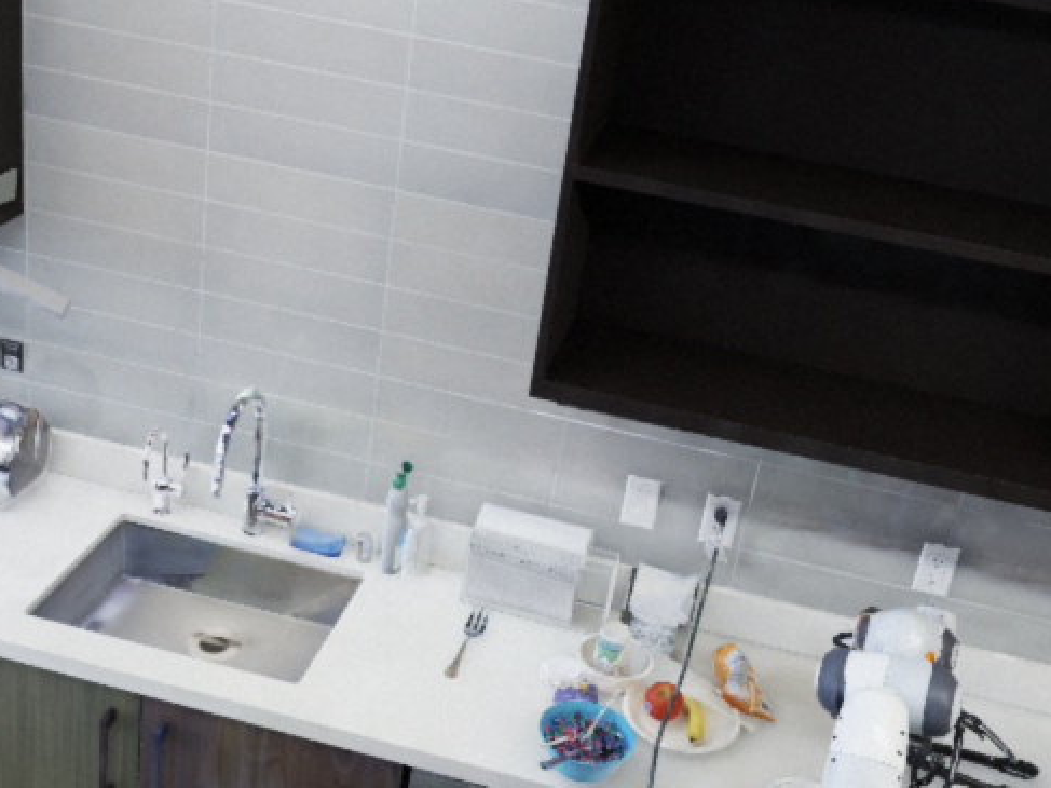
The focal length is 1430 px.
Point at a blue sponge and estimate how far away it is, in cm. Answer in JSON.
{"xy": [301, 536], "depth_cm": 311.6}
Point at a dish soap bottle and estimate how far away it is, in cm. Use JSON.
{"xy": [387, 562], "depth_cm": 304.4}
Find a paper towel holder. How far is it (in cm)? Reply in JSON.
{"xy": [577, 607], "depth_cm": 294.6}
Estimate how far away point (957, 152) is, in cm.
255.5
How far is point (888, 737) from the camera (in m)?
2.055
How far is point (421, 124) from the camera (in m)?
2.761
